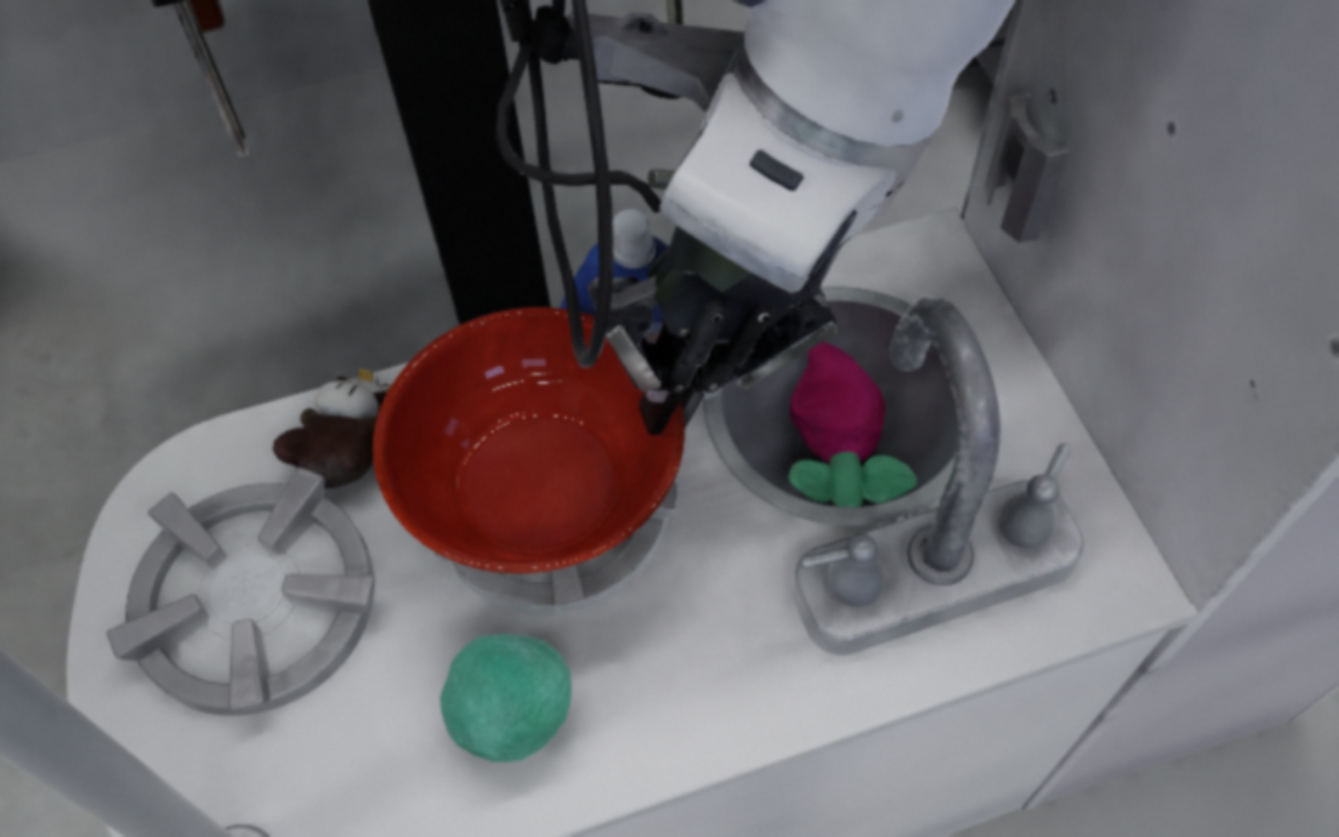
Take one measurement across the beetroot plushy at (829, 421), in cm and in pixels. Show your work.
Actual size ≈ 9.4 cm
Edge pixels: (807, 367), (862, 503)
Apparent size = √((862 - 807)² + (503 - 367)²) = 147 px
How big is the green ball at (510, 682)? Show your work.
Actual size ≈ 6.1 cm
Edge pixels: (485, 760), (526, 636)
Apparent size = √((526 - 485)² + (760 - 636)²) = 131 px
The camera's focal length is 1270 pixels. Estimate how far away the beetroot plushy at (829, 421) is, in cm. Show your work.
Distance = focal length × actual size / apparent size = 1270 × 9.4 / 147 = 81.2 cm
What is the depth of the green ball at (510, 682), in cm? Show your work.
Distance = focal length × actual size / apparent size = 1270 × 6.1 / 131 = 59.1 cm
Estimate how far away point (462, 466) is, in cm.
69.7
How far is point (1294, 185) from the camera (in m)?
0.51
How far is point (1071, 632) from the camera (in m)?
0.68
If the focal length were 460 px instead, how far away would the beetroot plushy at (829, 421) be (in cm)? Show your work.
Distance = focal length × actual size / apparent size = 460 × 9.4 / 147 = 29.4 cm
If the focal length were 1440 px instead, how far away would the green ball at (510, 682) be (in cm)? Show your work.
Distance = focal length × actual size / apparent size = 1440 × 6.1 / 131 = 67.1 cm
